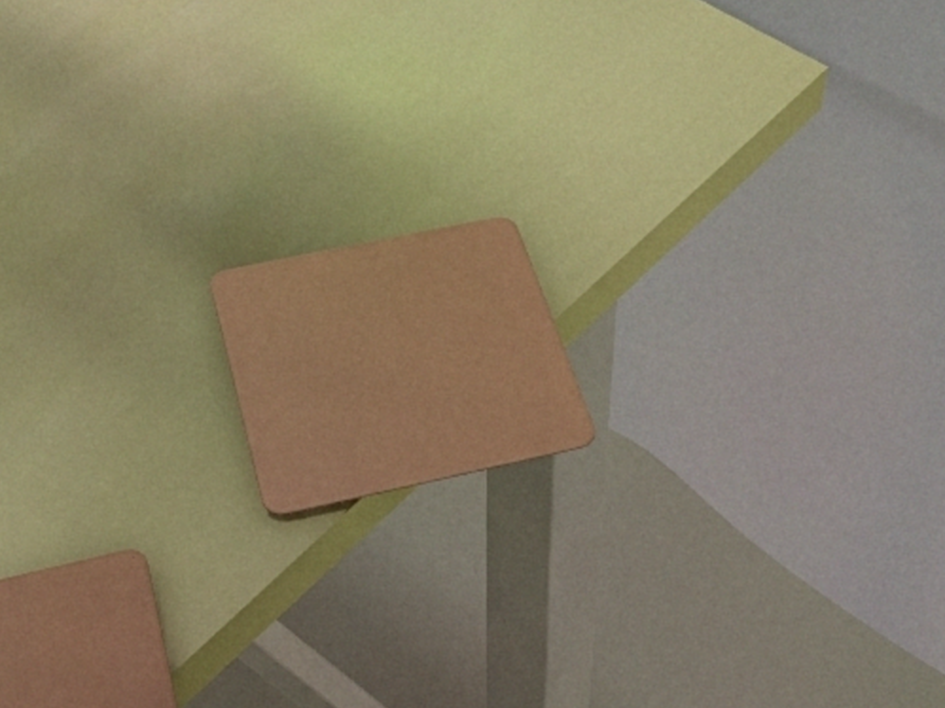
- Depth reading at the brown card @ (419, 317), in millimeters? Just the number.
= 688
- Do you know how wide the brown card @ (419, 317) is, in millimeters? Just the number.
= 99
